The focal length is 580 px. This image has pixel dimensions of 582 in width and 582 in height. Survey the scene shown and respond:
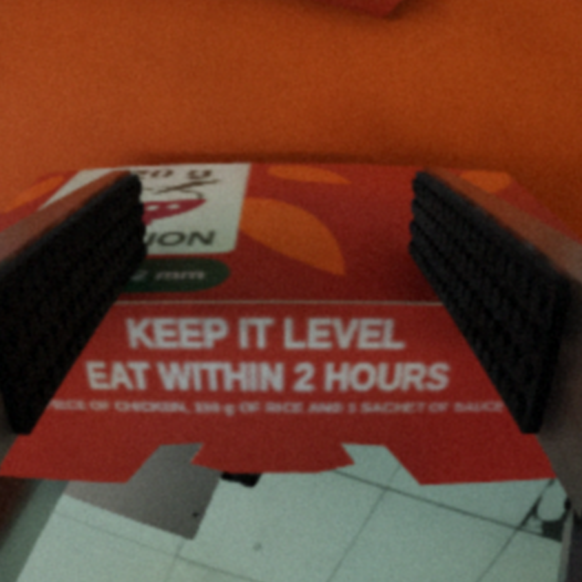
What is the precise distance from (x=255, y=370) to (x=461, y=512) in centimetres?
138.5

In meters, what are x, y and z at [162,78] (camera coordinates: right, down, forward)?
(-0.058, -0.098, 0.250)

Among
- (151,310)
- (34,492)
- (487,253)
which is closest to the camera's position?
(487,253)

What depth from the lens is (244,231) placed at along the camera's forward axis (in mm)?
149

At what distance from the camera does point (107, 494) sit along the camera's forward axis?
928 millimetres

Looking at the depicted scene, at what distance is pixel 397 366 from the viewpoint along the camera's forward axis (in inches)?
4.91

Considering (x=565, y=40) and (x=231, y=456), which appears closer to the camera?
(x=231, y=456)

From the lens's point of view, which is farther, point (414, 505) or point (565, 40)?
point (414, 505)

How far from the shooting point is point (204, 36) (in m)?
0.25

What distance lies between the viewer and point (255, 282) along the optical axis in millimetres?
124

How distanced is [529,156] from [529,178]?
1.1cm

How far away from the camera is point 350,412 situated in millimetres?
130

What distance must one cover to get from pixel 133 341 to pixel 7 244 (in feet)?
0.17

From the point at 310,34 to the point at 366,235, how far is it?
14.3 cm

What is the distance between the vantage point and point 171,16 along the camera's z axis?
24.3 centimetres

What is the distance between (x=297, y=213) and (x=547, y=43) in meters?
0.18

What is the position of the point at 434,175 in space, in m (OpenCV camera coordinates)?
(0.030, -0.024, 0.118)

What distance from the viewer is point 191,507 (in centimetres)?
93.7

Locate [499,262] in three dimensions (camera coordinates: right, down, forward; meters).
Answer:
(0.028, -0.004, 0.074)

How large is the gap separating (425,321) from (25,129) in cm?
22.2

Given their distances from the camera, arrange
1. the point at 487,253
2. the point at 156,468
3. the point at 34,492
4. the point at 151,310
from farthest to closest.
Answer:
the point at 156,468 → the point at 34,492 → the point at 151,310 → the point at 487,253

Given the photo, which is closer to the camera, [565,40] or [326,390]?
[326,390]

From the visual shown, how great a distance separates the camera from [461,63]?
9.85 inches
